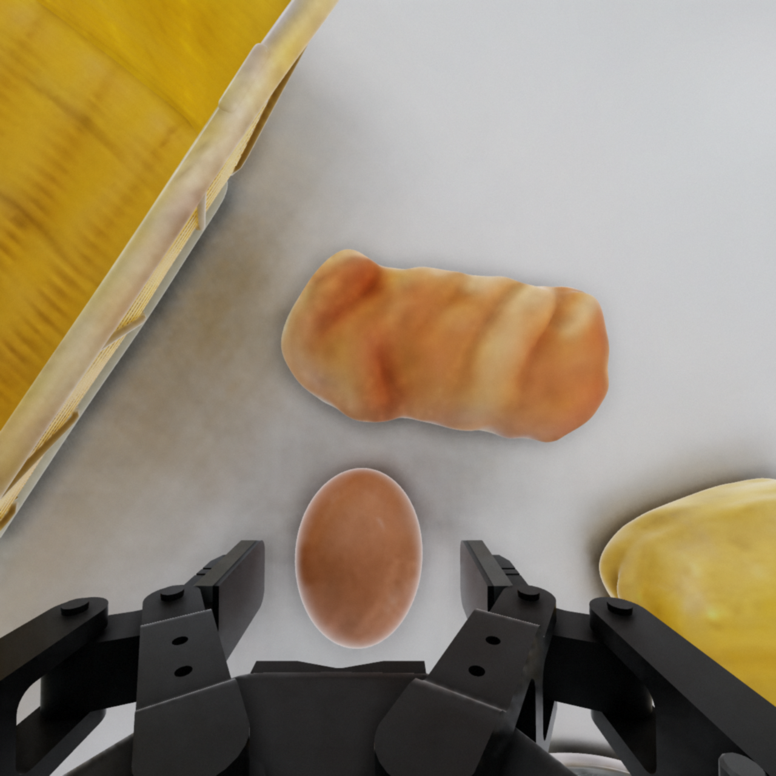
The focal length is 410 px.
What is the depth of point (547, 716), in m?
0.084
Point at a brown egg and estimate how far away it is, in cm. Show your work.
Location: (339, 558)
Edges: (358, 468), (358, 648)
Apparent size = 648 - 468 = 180 px
True size ≈ 5.6 cm
Distance from the camera = focal length * true size / apparent size = 410 * 5.6 / 180 = 12.8 cm
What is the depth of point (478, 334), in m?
0.134
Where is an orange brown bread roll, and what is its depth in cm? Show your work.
Location: (397, 342)
Edges: (285, 323), (608, 378)
Apparent size = sqrt((608 - 285)^2 + (378 - 323)^2) = 328 px
True size ≈ 10.8 cm
Distance from the camera = focal length * true size / apparent size = 410 * 10.8 / 328 = 13.5 cm
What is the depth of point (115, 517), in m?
0.167
